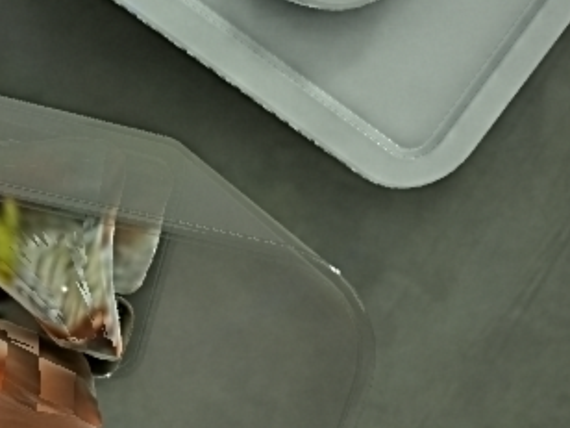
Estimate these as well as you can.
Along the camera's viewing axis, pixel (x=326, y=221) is 33.7 centimetres out.
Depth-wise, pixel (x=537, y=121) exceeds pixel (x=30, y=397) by 10.1 centimetres.
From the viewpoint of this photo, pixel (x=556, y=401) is 38.2 centimetres away.
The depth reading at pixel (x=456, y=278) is 35.6 centimetres.
